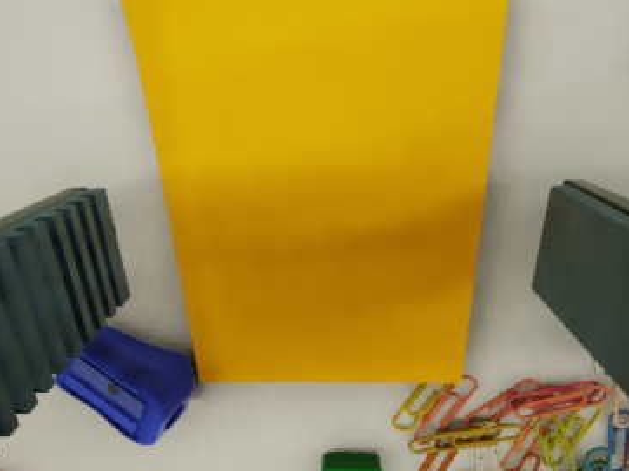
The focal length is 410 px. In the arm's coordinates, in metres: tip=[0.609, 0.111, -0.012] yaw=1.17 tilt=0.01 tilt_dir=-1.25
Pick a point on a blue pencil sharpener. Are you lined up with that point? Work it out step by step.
Blue pencil sharpener: pixel (115, 383)
Going straight down, the gripper lands at: (327, 213)
Gap right in the image ≈ -0.057 m
Gap up in the image ≈ -0.045 m
Image right, in the arm's axes = (cos(yaw), sin(yaw)) = (cos(1.17), sin(1.17)) = (0.390, 0.921)
Image up, in the arm's axes = (-sin(yaw), cos(yaw)) = (-0.921, 0.390)
Move = gap right * image right + gap up * image up = -0.057 * (0.390, 0.921) + (-0.045) * (-0.921, 0.390) = (0.019, -0.070) m
Target = tip + move = (0.609, 0.111) + (0.019, -0.070) = (0.628, 0.041) m
Distance to move = sqrt(0.019^2 + (-0.070)^2) = 0.073 m
Lined up (within 0.02 m)? 0.073 >= 0.02, so no
